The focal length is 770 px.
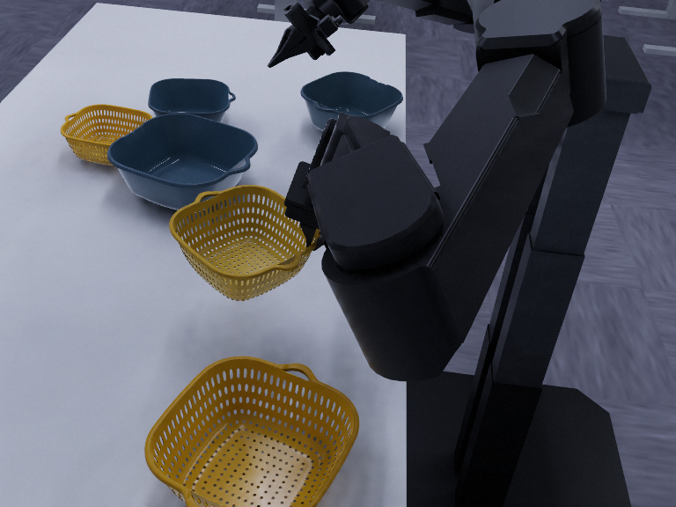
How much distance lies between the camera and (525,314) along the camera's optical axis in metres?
1.15

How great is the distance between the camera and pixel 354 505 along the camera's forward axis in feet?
2.75

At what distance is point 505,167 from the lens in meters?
0.58

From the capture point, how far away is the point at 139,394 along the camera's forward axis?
3.089 feet

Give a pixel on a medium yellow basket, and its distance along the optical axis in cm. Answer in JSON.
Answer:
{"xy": [232, 284], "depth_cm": 90.0}

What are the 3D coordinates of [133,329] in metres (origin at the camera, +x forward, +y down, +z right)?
(1.032, 0.102, -0.274)

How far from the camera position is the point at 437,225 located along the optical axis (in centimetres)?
50.1

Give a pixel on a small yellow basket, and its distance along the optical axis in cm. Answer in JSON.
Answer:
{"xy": [100, 154], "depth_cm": 132.4}

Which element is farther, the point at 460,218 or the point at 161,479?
the point at 161,479

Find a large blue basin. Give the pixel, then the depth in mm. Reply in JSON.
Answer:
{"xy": [172, 166], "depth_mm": 1368}

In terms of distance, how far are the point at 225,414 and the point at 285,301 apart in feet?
0.77

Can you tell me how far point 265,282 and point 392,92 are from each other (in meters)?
0.74

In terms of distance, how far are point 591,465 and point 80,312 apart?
41.93 inches

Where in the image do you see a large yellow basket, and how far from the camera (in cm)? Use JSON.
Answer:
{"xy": [257, 477], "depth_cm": 85.5}

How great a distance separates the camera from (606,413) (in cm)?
168.3

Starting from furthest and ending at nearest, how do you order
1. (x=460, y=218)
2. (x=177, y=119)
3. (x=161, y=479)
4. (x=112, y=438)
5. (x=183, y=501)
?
(x=177, y=119)
(x=112, y=438)
(x=183, y=501)
(x=161, y=479)
(x=460, y=218)

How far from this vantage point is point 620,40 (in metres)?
1.03

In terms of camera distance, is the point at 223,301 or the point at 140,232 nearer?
the point at 223,301

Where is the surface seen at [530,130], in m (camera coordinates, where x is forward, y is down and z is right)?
(0.628, -0.100, 0.156)

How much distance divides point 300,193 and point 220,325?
269 mm

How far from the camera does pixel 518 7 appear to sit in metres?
0.77
